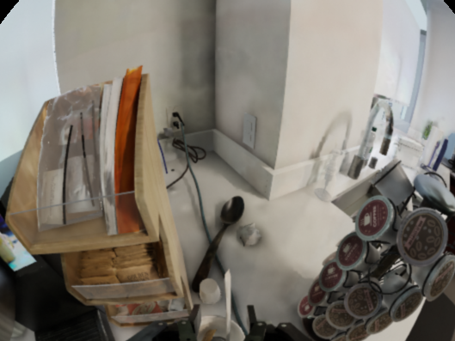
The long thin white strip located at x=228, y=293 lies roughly 41 millimeters from the fingertips.
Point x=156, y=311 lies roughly 213 millimeters from the fingertips.
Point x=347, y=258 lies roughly 153 millimeters from the fingertips.
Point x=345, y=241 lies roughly 168 millimeters from the fingertips.
